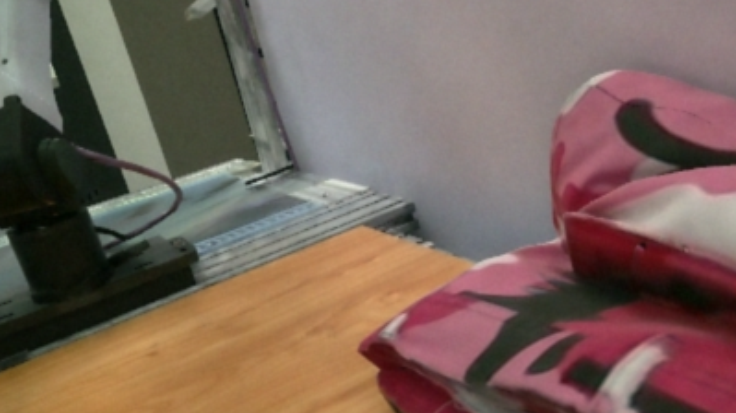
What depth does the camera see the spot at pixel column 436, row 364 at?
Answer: 258 millimetres
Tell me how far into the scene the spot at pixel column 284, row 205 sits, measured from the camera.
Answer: 734 millimetres
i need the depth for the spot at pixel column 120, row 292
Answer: 534 millimetres
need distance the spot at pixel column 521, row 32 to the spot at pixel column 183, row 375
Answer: 307 millimetres
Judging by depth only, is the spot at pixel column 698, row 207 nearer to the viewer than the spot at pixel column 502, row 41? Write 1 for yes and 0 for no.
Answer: 1
